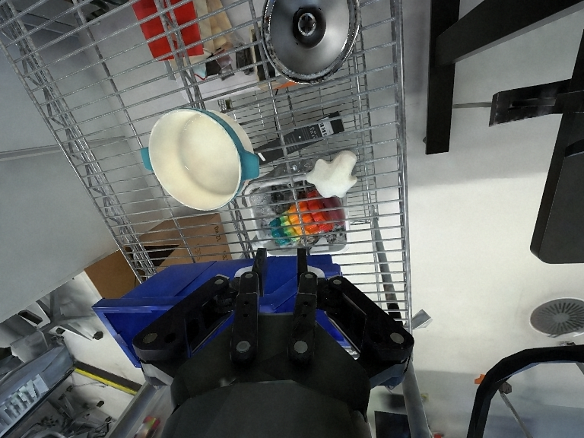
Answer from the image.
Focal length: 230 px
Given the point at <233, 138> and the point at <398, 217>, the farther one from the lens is the point at <398, 217>.
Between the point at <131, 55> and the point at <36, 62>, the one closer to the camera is the point at <36, 62>.
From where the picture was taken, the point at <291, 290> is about 277 mm away.
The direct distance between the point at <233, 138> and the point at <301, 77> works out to 100 mm.
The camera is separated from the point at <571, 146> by 199 mm.
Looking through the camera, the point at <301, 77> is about 250 mm away.
